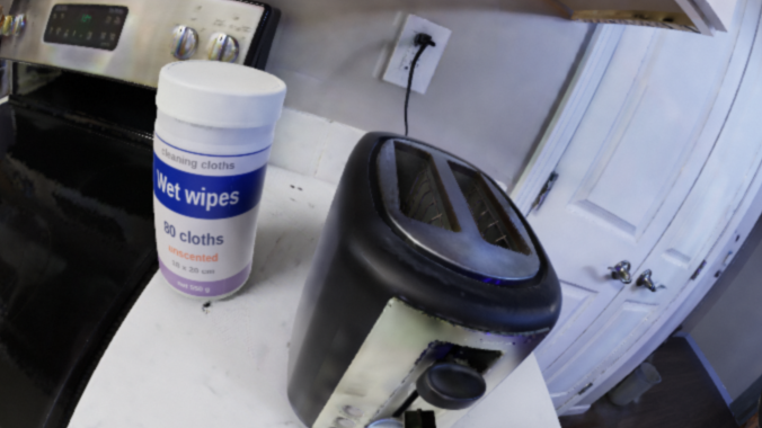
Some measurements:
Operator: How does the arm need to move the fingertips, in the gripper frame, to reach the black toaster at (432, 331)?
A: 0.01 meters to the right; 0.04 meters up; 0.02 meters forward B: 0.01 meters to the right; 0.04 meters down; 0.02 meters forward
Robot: A: 0.01 meters to the right; 0.04 meters up; 0.02 meters forward
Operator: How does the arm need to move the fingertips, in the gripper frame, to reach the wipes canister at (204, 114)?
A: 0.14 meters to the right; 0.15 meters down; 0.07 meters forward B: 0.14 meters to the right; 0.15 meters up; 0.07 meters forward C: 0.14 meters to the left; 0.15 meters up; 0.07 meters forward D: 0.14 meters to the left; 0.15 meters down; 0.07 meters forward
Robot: C: 0.14 meters to the left; 0.15 meters up; 0.07 meters forward
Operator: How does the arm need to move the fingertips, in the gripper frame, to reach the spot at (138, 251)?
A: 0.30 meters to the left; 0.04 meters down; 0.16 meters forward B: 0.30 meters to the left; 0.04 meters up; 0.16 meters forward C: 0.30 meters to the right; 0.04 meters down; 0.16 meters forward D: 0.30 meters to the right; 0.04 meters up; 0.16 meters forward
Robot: B: 0.30 meters to the left; 0.04 meters up; 0.16 meters forward
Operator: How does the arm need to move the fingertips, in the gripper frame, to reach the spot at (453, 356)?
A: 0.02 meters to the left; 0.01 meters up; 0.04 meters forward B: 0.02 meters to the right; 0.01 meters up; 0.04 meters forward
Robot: B: 0.02 meters to the right; 0.01 meters up; 0.04 meters forward
